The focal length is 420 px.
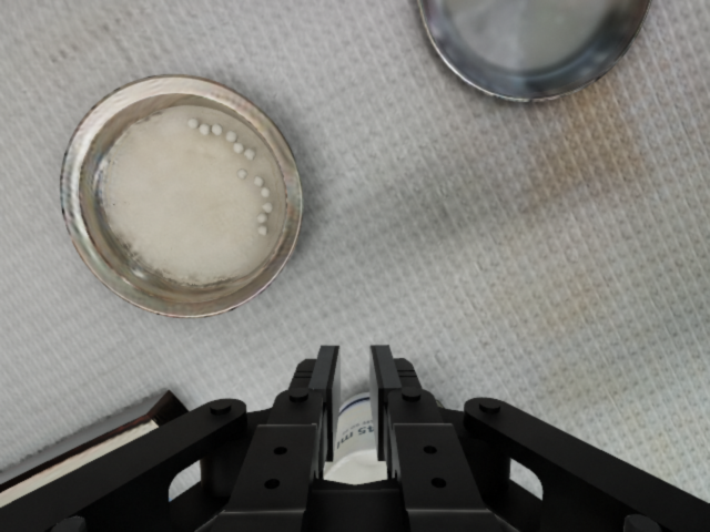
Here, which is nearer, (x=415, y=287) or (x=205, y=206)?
(x=205, y=206)

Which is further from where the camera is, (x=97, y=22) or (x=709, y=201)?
(x=709, y=201)

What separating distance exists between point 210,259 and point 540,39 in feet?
0.805

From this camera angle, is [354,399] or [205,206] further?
[354,399]

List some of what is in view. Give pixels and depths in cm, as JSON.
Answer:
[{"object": "steel bowl", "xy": [212, 98], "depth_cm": 23.1}, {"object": "whitish food", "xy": [191, 202], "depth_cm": 25.5}]

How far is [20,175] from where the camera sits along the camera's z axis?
0.273m

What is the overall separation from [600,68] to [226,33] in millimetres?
228

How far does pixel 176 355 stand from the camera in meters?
0.294

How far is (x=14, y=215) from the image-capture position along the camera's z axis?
0.277 metres

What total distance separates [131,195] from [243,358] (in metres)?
0.127

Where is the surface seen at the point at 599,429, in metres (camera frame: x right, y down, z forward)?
(0.176, 0.118, 0.306)

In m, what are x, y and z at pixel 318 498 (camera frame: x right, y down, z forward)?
(-0.006, 0.041, 0.074)

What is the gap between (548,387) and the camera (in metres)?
0.300

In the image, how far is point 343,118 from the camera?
26.9cm

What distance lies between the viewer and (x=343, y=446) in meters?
0.241

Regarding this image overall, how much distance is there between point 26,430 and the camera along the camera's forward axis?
30.2 centimetres

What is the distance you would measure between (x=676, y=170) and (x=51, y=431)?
46.3 centimetres

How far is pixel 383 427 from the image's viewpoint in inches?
4.63
